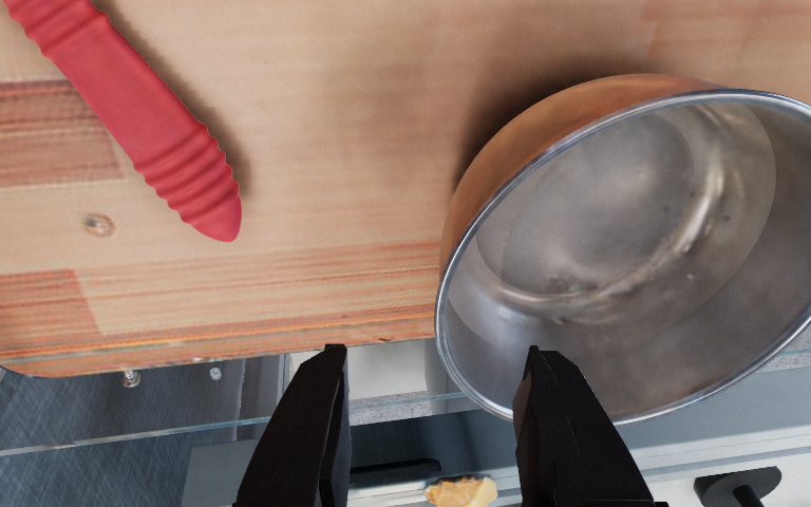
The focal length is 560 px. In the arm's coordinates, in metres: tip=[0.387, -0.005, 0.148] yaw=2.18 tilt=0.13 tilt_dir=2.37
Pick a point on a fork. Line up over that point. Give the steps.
Fork: at (100, 55)
Going straight down, the gripper lands at: (398, 217)
Offset right in the picture ≈ -0.074 m
Offset up in the picture ≈ 0.059 m
Picture right, in the arm's axes = (cos(yaw), sin(yaw)) = (cos(2.18), sin(2.18)) = (-0.572, 0.820)
Picture up, in the arm's axes = (-sin(yaw), cos(yaw)) = (-0.820, -0.572)
Move = offset right * picture right + offset up * picture up = -0.074 * (-0.572, 0.820) + 0.059 * (-0.820, -0.572) = (-0.006, -0.094) m
Goal = tip + move = (0.387, -0.005) + (-0.006, -0.094) = (0.381, -0.099) m
Length of the move = sqrt((-0.006)^2 + (-0.094)^2) = 0.094 m
Lined up before moving (within 0.02 m)? 0.094 >= 0.02, so no
